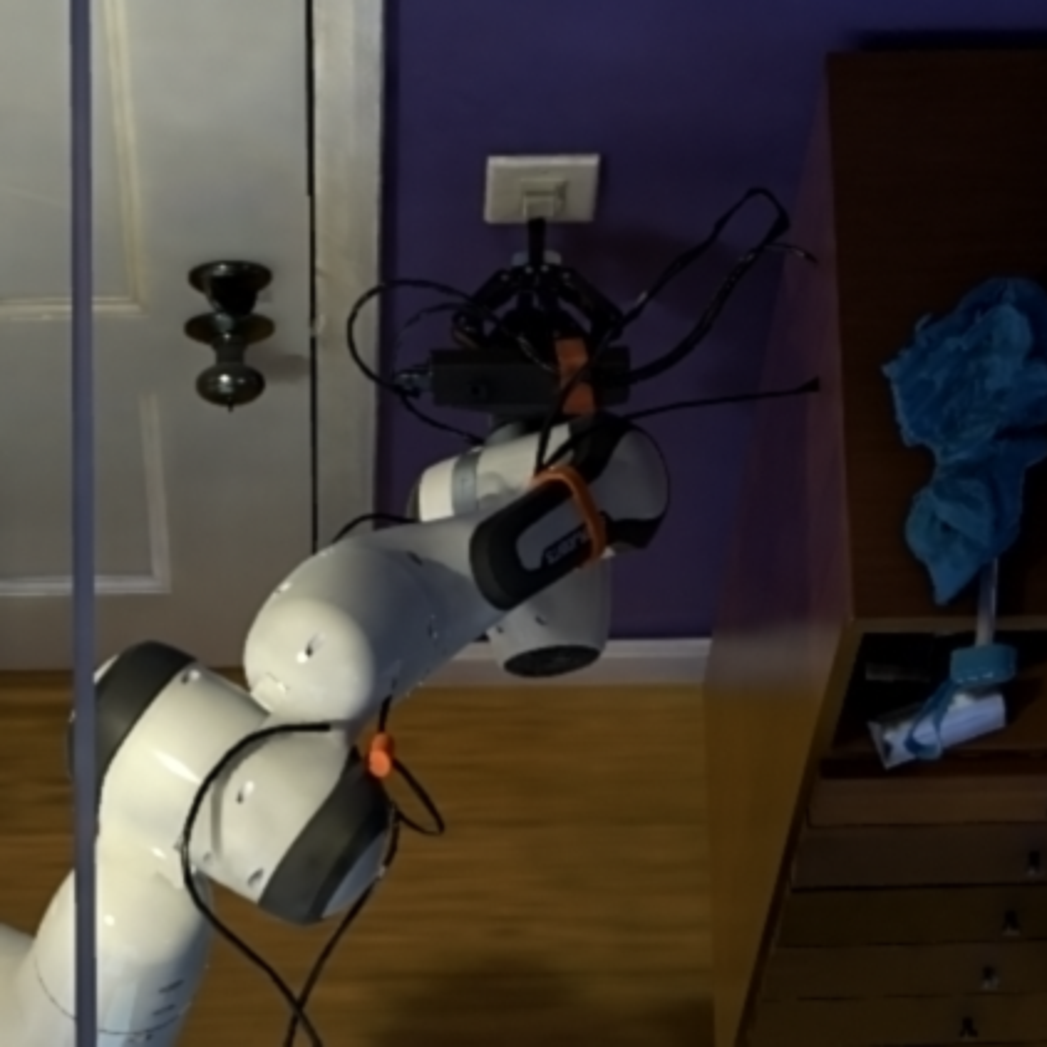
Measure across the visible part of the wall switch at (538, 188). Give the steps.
Real span ≈ 8.0 cm
Opposite edges: (486, 190), (597, 187)
Apparent span = √((597 - 486)² + (190 - 187)²) = 111 px
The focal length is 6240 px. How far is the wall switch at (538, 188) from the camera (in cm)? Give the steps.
Depth = focal length × real span / apparent span = 6240 × 8.0 / 111 = 449.7 cm
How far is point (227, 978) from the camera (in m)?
5.492
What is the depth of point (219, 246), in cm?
459.3
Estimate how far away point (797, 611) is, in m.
4.527
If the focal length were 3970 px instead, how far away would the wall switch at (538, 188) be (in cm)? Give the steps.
Depth = focal length × real span / apparent span = 3970 × 8.0 / 111 = 286.1 cm
